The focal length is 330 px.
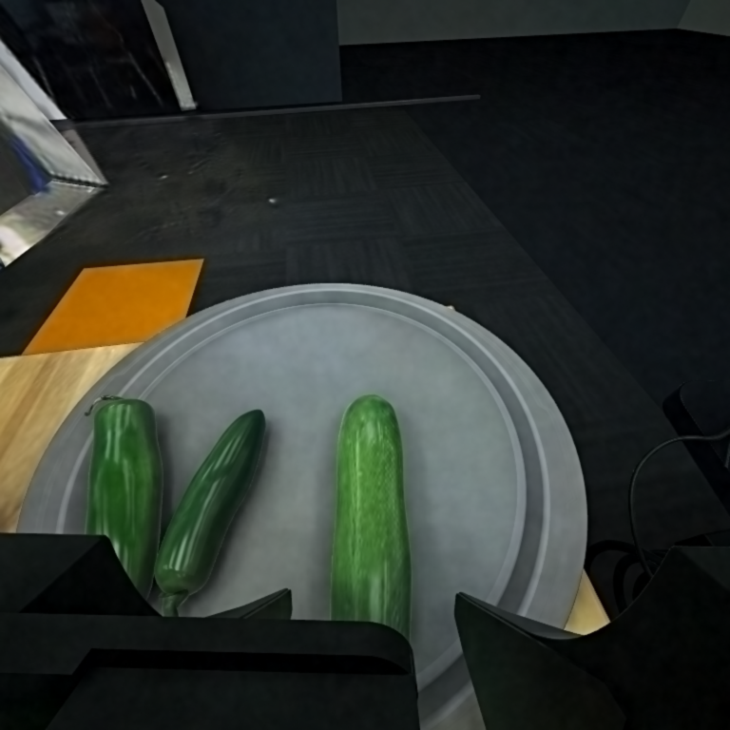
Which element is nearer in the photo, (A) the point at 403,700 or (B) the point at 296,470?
(A) the point at 403,700

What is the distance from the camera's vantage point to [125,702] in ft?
0.09

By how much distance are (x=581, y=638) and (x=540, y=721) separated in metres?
0.03

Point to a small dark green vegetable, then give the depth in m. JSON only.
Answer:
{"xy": [226, 472], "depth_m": 0.193}

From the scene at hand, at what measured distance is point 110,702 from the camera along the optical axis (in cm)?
2.7

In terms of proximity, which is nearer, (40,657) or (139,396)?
(40,657)

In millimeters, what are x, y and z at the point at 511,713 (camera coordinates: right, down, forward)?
(38, 89, 84)

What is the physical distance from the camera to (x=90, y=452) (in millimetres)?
227

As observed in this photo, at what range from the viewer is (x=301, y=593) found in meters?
0.18

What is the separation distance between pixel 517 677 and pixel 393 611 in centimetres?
7.1

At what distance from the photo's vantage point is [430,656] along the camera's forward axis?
0.16 metres

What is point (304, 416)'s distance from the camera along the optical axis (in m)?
0.25

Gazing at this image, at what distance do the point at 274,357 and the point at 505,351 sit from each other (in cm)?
19.5

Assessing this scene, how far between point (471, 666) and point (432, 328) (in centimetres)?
23.7

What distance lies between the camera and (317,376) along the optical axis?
27.3 centimetres

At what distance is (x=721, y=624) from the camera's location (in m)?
0.04

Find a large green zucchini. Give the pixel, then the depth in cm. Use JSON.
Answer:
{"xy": [360, 522], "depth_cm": 16.2}

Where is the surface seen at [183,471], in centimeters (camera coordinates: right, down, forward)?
(-12.2, 7.2, 22.3)

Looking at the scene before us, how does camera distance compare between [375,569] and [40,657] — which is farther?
[375,569]
